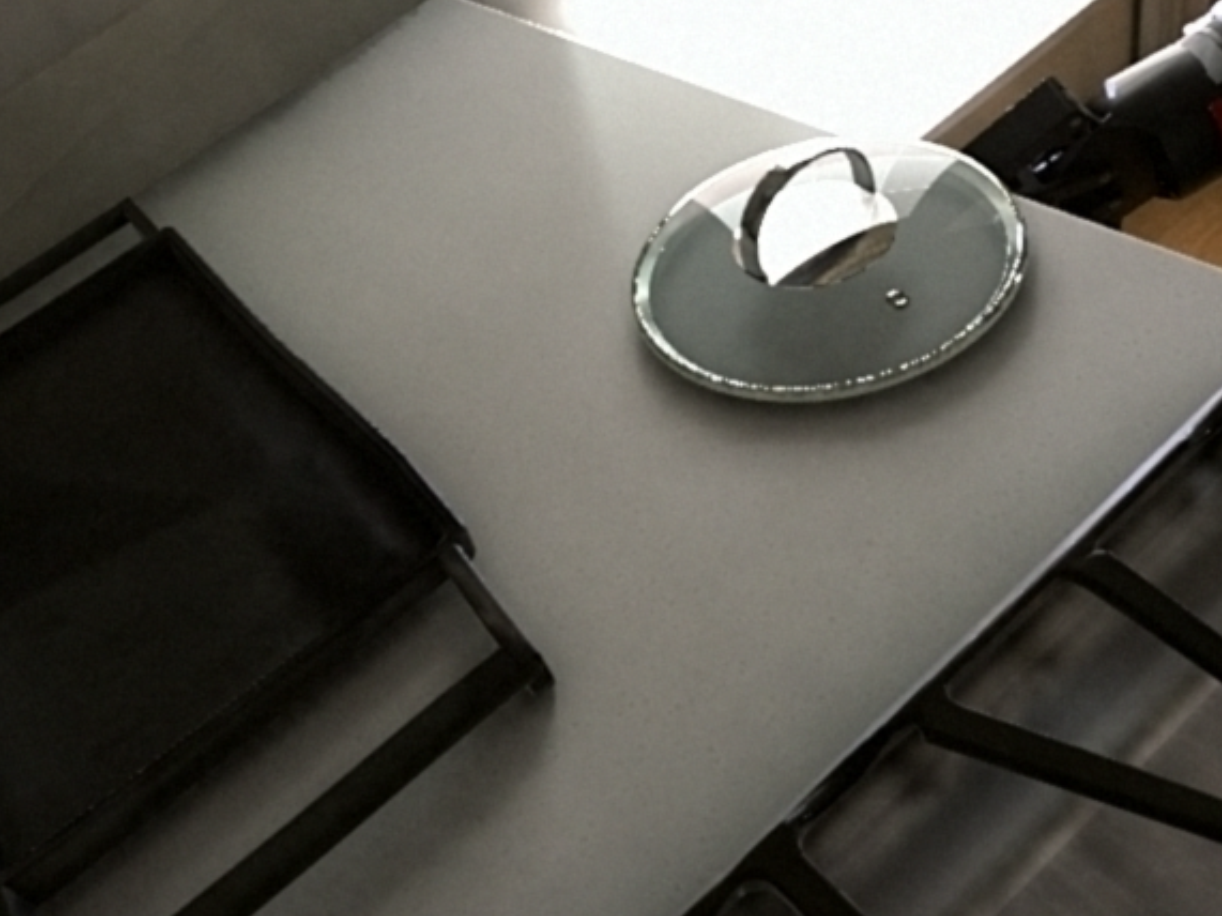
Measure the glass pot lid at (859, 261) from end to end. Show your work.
True size ~ 17.2 cm
Edges: (637, 323), (1022, 216)
Apparent size = sqrt((1022 - 637)**2 + (323 - 216)**2) = 400 px
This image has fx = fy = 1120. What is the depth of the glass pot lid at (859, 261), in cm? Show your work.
Distance = focal length * true size / apparent size = 1120 * 17.2 / 400 = 48.2 cm
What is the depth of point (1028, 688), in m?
0.356
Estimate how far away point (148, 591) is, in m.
0.515
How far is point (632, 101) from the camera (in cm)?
68.3
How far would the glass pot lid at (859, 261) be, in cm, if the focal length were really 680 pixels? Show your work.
Distance = focal length * true size / apparent size = 680 * 17.2 / 400 = 29.2 cm
